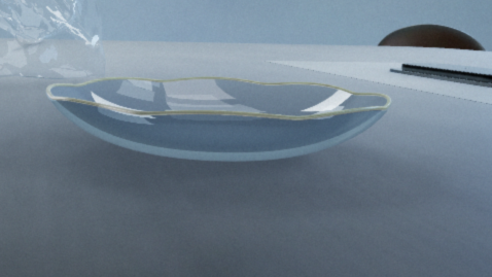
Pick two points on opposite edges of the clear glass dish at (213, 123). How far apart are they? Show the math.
True size ≈ 12.4 cm
Edges: (59, 111), (371, 125)
Size in pixels = √((371 - 59)² + (125 - 111)²) = 312 px
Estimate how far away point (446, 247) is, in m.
0.188
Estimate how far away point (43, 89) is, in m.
0.585
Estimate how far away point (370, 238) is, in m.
0.195
